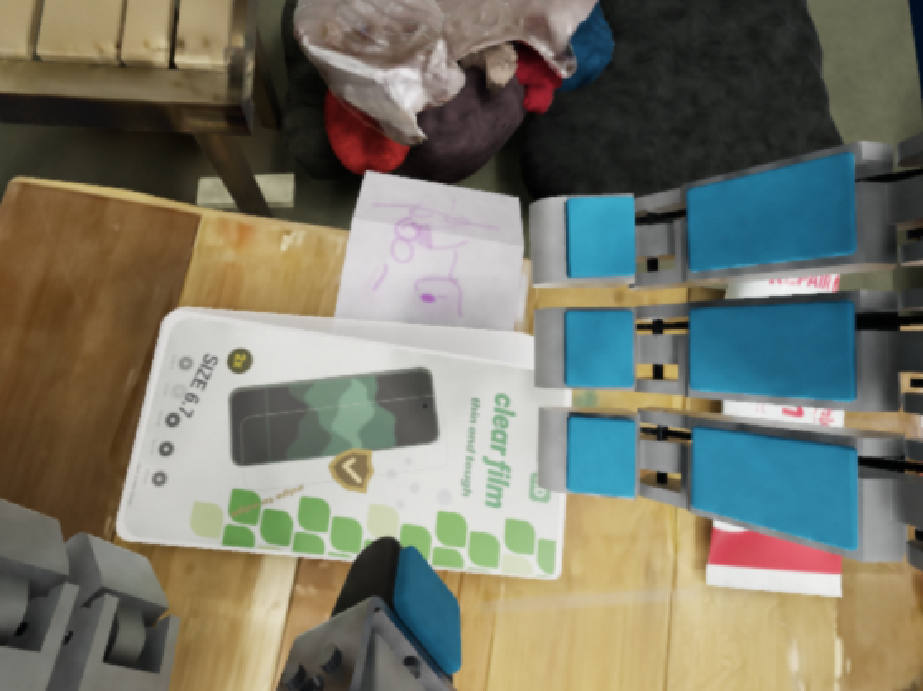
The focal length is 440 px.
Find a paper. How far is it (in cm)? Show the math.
Pixel: (467, 258)
Edge pixels: (347, 244), (520, 272)
Apparent size = √((520 − 347)² + (272 − 244)²) = 175 px
Actual size ≈ 8.2 cm
Distance from the camera = focal length × actual size / apparent size = 440 × 8.2 / 175 = 20.6 cm
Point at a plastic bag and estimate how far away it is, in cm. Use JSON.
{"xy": [430, 22], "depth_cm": 69.6}
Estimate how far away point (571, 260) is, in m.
0.120
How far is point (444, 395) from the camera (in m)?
0.181
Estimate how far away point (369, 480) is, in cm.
17.4
